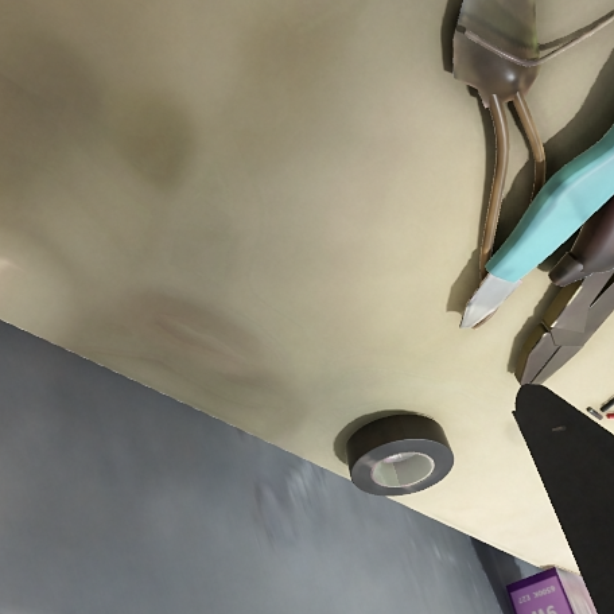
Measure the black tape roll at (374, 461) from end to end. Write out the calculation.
Actual span ≈ 6.3 cm
Edges: (349, 467), (448, 442)
Apparent span = √((448 - 349)² + (467 - 442)²) = 102 px
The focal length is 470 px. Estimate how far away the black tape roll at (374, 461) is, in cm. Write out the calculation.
Distance from the camera = focal length × actual span / apparent span = 470 × 6.3 / 102 = 29.0 cm
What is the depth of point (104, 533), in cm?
25.4
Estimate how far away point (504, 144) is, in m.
0.181
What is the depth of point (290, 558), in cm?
32.9
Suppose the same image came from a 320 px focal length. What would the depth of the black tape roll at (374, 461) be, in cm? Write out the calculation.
Distance from the camera = focal length × actual span / apparent span = 320 × 6.3 / 102 = 19.8 cm
